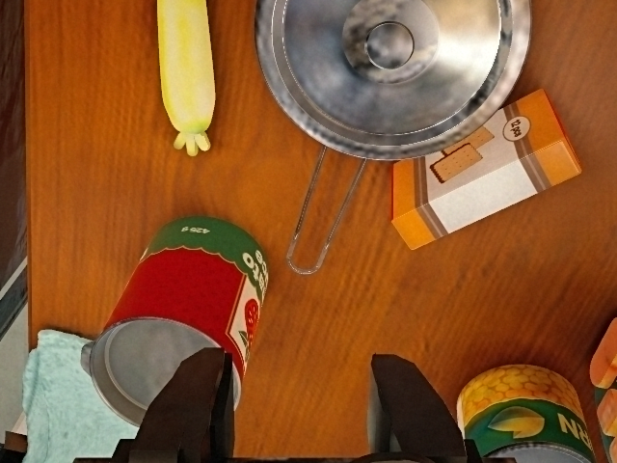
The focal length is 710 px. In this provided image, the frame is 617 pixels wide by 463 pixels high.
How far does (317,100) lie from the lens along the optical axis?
28.0cm

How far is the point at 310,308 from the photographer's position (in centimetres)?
37.4

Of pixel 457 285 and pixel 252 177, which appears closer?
pixel 252 177

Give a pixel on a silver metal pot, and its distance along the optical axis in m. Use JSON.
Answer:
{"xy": [321, 158], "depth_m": 0.294}

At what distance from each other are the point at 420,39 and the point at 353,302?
0.155 m

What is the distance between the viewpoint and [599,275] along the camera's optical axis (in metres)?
0.344

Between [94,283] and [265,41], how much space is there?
18.1 cm

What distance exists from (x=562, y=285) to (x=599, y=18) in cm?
13.1

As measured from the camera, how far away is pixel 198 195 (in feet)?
1.125

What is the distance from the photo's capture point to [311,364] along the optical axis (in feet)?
1.301

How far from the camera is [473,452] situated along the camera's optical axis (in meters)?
0.160

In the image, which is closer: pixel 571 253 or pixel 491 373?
pixel 571 253

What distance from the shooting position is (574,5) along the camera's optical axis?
276mm

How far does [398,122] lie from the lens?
0.281 meters

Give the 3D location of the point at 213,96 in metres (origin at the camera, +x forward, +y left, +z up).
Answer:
(0.301, 0.040, 0.057)

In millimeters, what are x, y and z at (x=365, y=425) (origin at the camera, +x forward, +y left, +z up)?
(419, -34, -115)

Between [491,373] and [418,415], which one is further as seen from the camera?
[491,373]

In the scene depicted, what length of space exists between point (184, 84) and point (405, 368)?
16.0 cm
